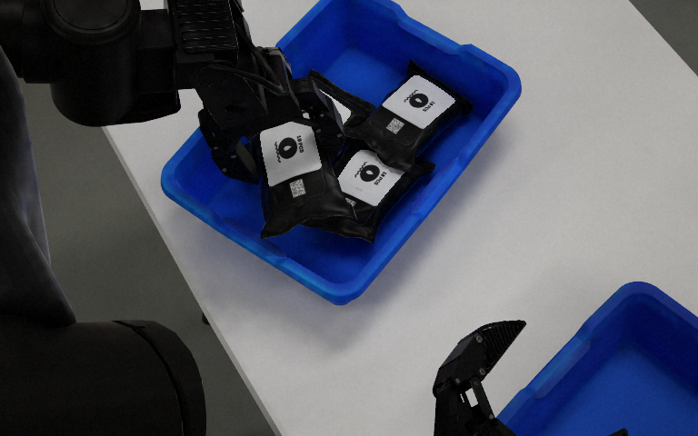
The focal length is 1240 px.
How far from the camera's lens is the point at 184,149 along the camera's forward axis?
48.24 inches

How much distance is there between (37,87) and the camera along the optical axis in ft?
7.59

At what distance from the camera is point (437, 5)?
1.41m

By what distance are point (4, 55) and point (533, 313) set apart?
2.671 ft

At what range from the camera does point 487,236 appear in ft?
4.14

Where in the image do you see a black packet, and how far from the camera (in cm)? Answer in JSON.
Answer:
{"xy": [392, 123], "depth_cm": 127.2}

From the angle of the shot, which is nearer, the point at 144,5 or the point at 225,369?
the point at 144,5

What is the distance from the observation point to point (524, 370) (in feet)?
3.90

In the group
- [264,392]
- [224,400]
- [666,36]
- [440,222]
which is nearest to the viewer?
[264,392]

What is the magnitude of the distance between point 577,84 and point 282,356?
0.45 meters

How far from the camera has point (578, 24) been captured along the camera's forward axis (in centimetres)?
139.4

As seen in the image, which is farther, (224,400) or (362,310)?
(224,400)

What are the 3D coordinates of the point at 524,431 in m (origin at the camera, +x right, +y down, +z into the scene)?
(0.158, 0.192, 1.117)

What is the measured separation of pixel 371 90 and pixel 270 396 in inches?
14.45

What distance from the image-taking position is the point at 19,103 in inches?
18.91

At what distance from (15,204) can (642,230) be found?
2.931 feet

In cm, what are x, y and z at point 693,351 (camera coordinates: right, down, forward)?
(31.6, 12.3, 114.0)

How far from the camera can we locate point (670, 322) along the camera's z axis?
114.0 centimetres
